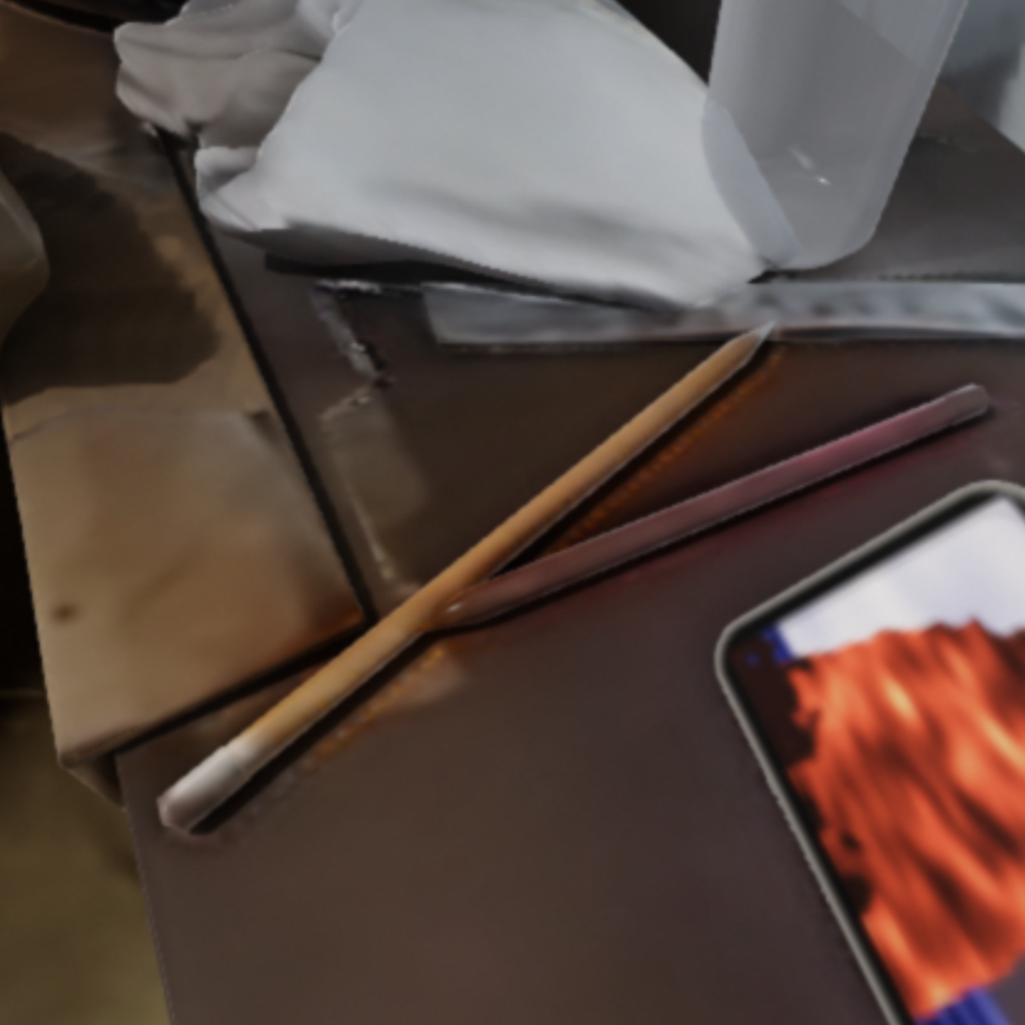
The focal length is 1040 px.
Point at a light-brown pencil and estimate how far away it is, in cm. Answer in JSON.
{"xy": [349, 670], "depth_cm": 20.3}
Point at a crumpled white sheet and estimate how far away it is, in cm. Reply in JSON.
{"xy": [406, 138], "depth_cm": 27.0}
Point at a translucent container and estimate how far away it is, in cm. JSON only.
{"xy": [812, 182], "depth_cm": 28.1}
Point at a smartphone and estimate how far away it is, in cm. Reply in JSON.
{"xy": [904, 687], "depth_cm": 18.6}
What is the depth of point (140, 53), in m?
0.296
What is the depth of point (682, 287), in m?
0.290
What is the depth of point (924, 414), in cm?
26.4
